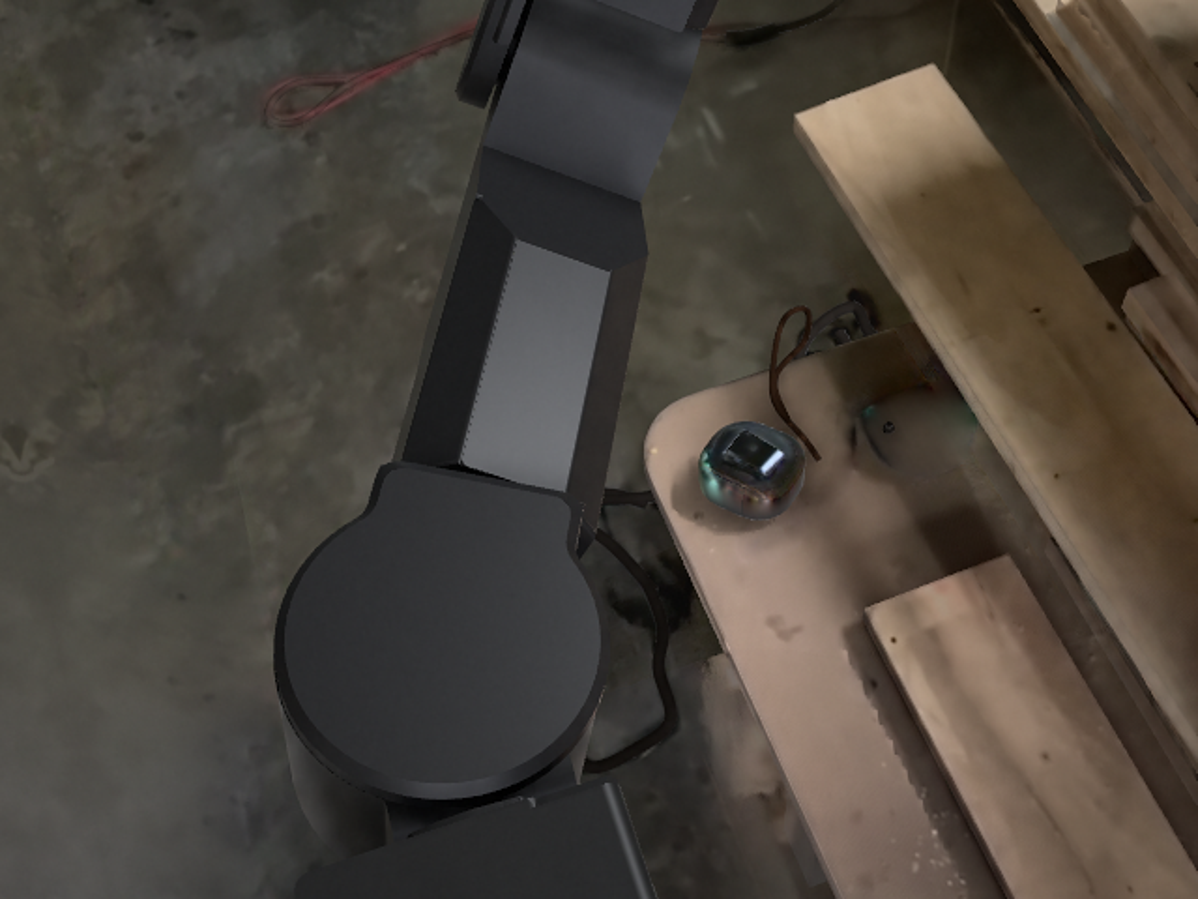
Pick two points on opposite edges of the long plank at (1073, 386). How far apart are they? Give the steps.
Real size ≈ 11.3 cm
Endpoints: (991, 439), (1139, 344)
Apparent size = √((1139 - 991)² + (439 - 344)²) = 176 px
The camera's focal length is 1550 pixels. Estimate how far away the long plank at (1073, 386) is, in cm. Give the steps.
Distance from the camera = focal length · real size / apparent size = 1550 · 11.3 / 176 = 99.5 cm
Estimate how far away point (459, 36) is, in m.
2.394
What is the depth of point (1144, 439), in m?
0.935
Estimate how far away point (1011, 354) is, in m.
0.972
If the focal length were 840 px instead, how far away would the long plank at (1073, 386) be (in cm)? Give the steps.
Distance from the camera = focal length · real size / apparent size = 840 · 11.3 / 176 = 53.9 cm
